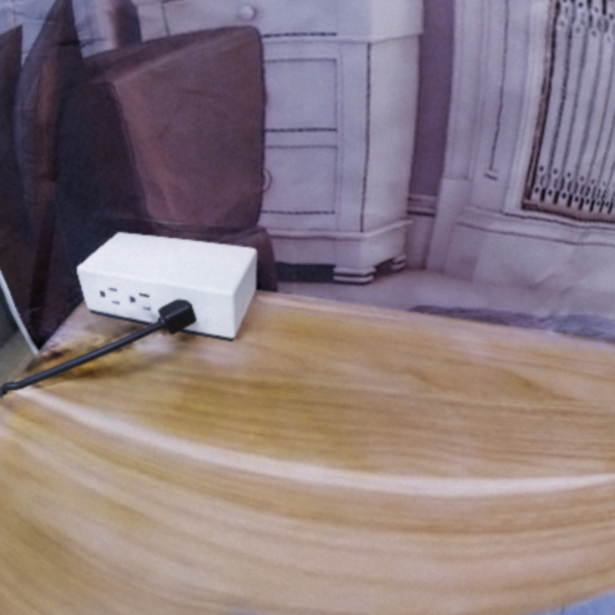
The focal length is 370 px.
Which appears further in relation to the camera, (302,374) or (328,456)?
(302,374)

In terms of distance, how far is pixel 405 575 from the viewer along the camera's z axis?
0.152 meters

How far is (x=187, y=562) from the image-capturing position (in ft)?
0.486

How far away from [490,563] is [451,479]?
61mm

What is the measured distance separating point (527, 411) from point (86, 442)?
0.315 m

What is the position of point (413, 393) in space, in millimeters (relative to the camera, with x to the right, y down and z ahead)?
(77, 63, 255)

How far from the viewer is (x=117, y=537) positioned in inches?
5.92

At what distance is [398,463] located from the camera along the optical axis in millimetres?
209

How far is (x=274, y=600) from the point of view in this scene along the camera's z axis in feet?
0.455

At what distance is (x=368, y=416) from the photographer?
237 mm

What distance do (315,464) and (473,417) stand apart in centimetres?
12.1

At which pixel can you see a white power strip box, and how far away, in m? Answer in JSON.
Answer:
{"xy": [144, 268], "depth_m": 0.265}

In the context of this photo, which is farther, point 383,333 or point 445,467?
point 383,333

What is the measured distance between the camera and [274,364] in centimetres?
26.7

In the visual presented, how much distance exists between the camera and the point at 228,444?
210mm

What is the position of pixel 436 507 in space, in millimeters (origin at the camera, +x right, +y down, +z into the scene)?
(77, 118, 185)

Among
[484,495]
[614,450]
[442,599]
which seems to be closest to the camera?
[442,599]

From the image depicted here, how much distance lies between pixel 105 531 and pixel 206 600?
6.6 centimetres
